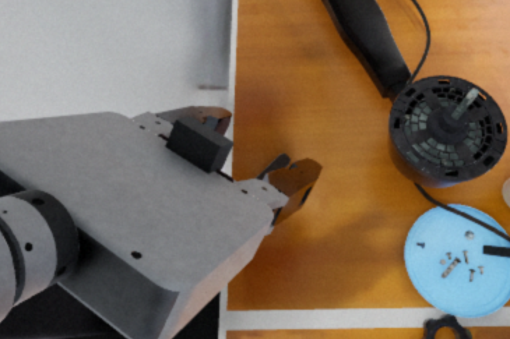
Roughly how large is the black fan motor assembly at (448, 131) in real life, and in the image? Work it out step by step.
Physical size ≈ 12.9 cm
Edges: (388, 131), (507, 131)
Size in pixels = 507 - 388 = 119 px
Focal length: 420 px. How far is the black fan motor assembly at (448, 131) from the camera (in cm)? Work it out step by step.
Depth = focal length * physical size / size in pixels = 420 * 12.9 / 119 = 45.5 cm
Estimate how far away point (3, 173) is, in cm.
20.9
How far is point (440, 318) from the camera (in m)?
0.463
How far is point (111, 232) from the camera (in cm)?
19.9
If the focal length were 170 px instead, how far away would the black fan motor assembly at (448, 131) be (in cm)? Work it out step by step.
Depth = focal length * physical size / size in pixels = 170 * 12.9 / 119 = 18.4 cm
